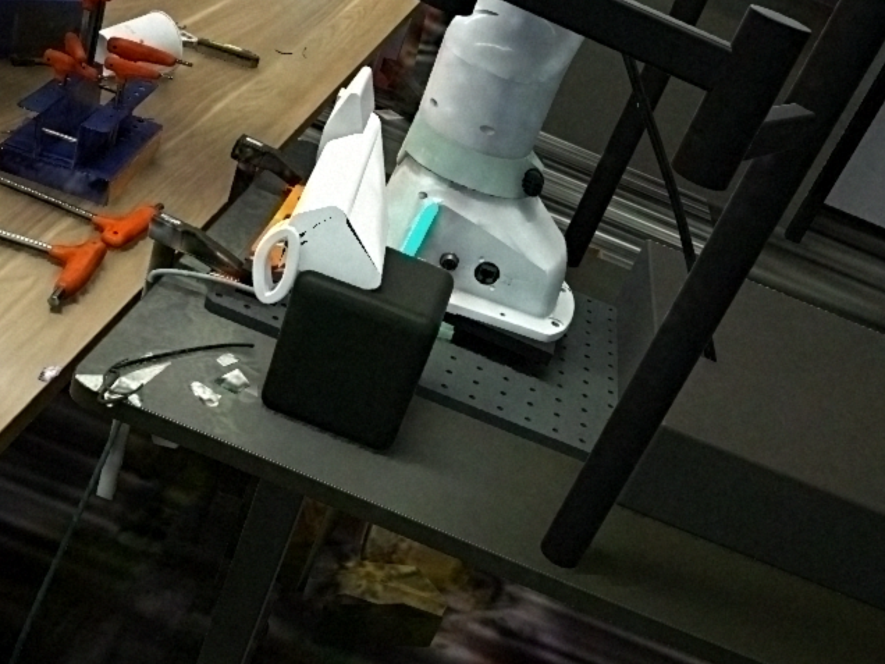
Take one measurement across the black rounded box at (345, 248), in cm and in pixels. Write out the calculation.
Physical size: about 14.4 cm
Edges: (279, 222), (451, 291)
Size in the image = sqrt((451 - 279)^2 + (291 - 222)^2) = 185 px
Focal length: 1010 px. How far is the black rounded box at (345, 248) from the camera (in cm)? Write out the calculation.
Distance = focal length * physical size / size in the image = 1010 * 14.4 / 185 = 78.6 cm
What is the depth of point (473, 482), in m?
0.78
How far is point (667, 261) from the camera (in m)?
1.07
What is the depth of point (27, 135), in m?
1.10
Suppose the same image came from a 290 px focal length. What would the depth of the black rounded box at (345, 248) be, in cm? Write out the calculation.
Distance = focal length * physical size / size in the image = 290 * 14.4 / 185 = 22.6 cm
